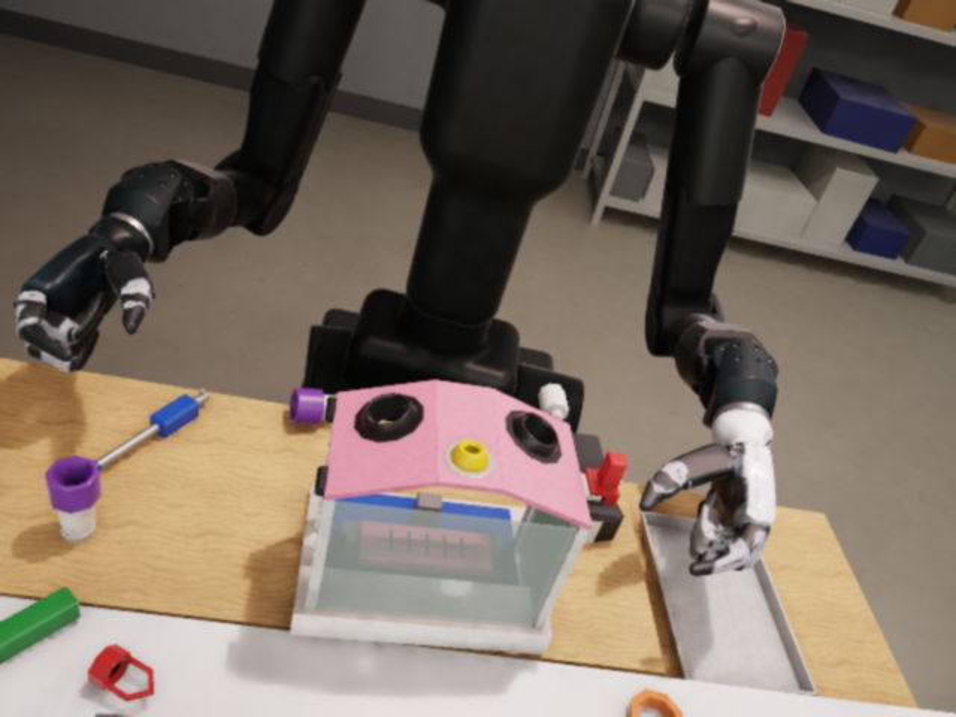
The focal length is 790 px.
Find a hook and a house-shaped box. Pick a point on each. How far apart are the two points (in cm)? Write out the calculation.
Hook: pixel (21, 623), depth ≈ 53.1 cm
House-shaped box: pixel (418, 598), depth ≈ 58.3 cm
Gap across the image ≈ 26.5 cm
Depth gap = 58.3 - 53.1 = 5.2 cm
Distance = √(gap across the image² + depth gap²) = √(26.5² + 5.2²) = 27.0 cm
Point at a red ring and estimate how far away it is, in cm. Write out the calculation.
Position in the image: (106, 666)
Edge pixels: (95, 658), (153, 693)
Span in pixels = √((153 - 95)² + (693 - 658)²) = 68 px
Actual span ≈ 4.5 cm
Distance from the camera = focal length × actual span / span in pixels = 790 × 4.5 / 68 = 52.3 cm
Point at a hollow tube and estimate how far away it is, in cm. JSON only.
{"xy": [308, 401], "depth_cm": 75.3}
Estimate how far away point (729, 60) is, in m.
0.816
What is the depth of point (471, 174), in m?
0.870
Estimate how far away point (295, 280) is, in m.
2.293
